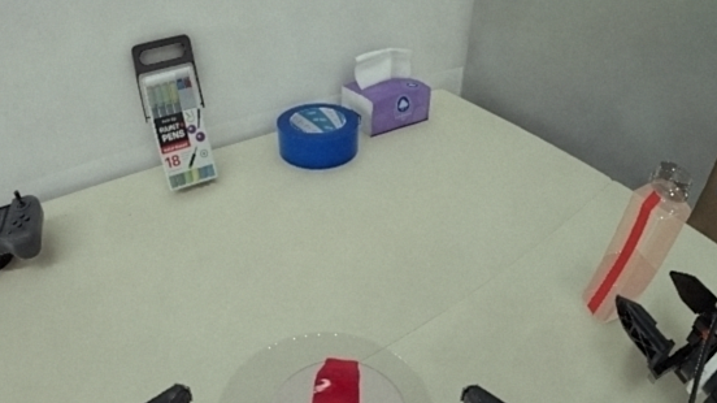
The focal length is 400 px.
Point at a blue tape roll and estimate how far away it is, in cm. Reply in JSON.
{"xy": [311, 128], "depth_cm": 61.1}
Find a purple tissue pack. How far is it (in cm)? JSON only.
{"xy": [399, 107], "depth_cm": 62.5}
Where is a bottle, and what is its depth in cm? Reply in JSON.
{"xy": [665, 189], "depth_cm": 23.8}
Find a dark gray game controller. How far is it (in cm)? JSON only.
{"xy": [4, 233], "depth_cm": 31.5}
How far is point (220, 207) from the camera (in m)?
0.468
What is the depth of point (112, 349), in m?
0.287
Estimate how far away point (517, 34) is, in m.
0.682
